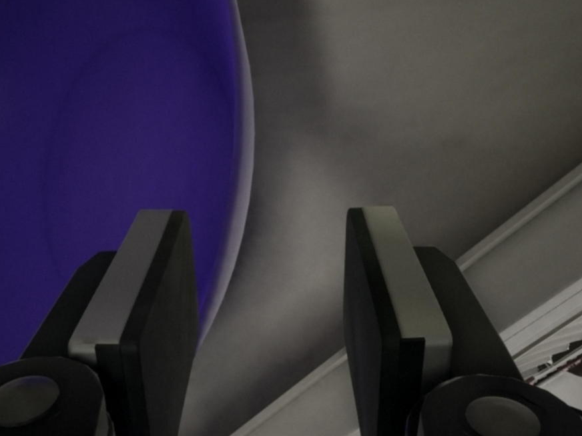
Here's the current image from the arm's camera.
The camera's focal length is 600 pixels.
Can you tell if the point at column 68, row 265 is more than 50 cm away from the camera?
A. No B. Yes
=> A.
